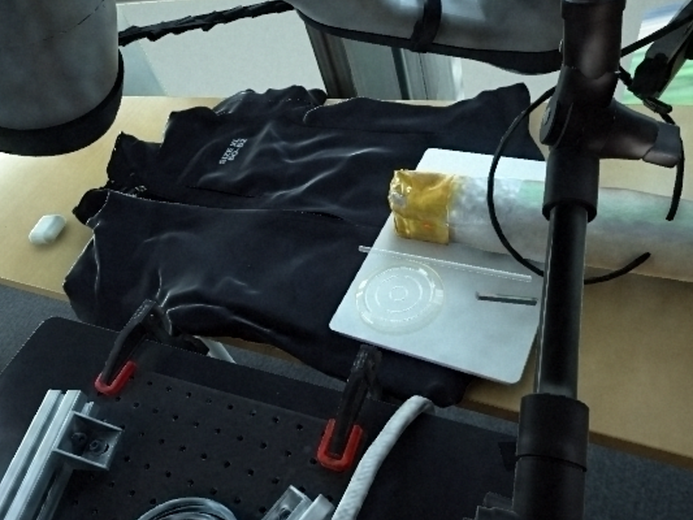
Q: What's the range from the camera to the small white case seen at 47,232?
A: 28.1 centimeters
B: 156.9 centimeters
C: 88.5 centimeters
D: 49.9 centimeters
A: C
Q: How far away does pixel 350,9 sit from the point where this was shot?
A: 10.5 centimeters
B: 40.9 centimeters
C: 80.8 centimeters
D: 20.8 centimeters
A: B
Q: How far off is the small white case seen at 47,232 from the white board seen at 472,336?
A: 33.7 centimeters
B: 67.5 centimeters
C: 16.8 centimeters
D: 135.2 centimeters
A: B
Q: Farther one, the white board seen at 472,336 or pixel 576,102?
A: the white board seen at 472,336
B: pixel 576,102
A: A
Q: What's the range from the camera to pixel 551,277?
A: 50.6 centimeters
B: 26.6 centimeters
C: 182.4 centimeters
D: 96.0 centimeters
A: B
Q: Check whether pixel 14,206 lies at a greater depth than pixel 202,280.
A: No
B: Yes
A: B
Q: Quick check: how far is pixel 551,277 from pixel 14,206?
A: 62.3 centimeters
B: 100.2 centimeters
A: B
